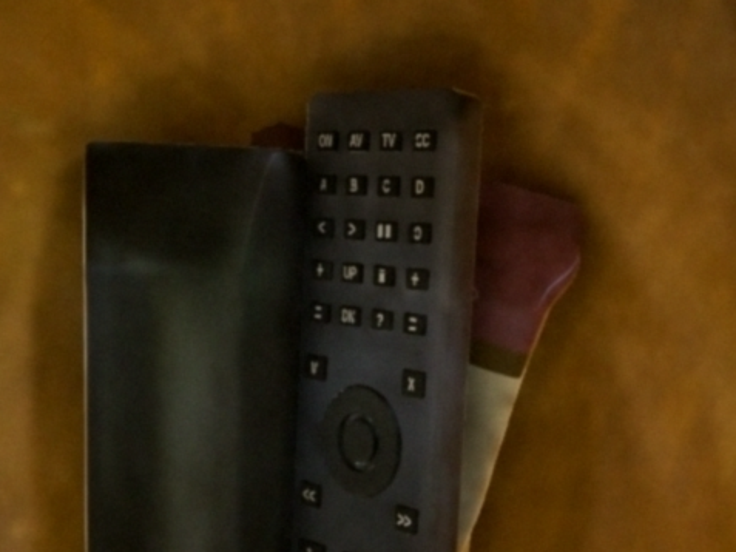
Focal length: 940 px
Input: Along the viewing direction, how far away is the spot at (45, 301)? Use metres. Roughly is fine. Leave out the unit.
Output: 0.26
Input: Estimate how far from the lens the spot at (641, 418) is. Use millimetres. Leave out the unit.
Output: 239
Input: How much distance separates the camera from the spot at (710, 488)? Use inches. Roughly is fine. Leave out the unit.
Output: 9
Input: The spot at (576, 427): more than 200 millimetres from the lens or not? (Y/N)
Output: Y.
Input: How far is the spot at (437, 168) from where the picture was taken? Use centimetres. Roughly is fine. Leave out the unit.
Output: 20
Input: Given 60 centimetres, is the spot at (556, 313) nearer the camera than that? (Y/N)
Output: Y.
